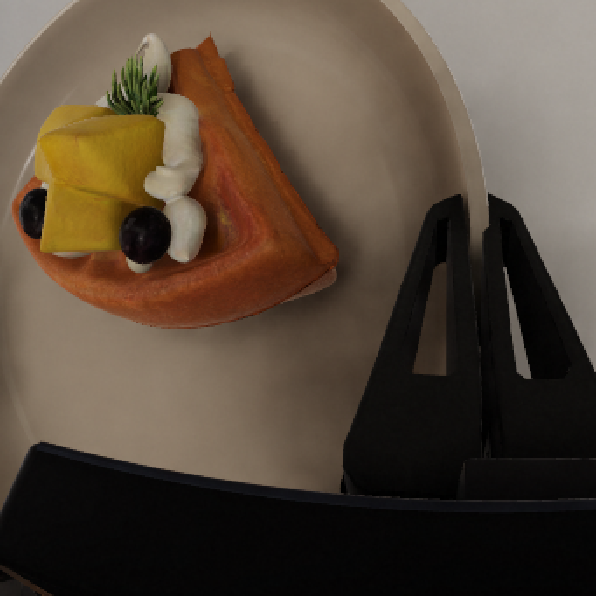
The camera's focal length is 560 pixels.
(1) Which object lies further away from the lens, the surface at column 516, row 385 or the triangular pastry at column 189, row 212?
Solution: The triangular pastry at column 189, row 212.
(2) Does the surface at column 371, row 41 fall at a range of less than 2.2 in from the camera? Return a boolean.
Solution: False
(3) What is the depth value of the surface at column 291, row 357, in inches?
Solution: 5.9 in.
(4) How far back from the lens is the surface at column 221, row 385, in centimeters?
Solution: 15.9 cm.
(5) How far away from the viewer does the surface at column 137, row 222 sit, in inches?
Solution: 4.5 in.
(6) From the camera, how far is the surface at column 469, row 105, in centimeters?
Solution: 24.4 cm.
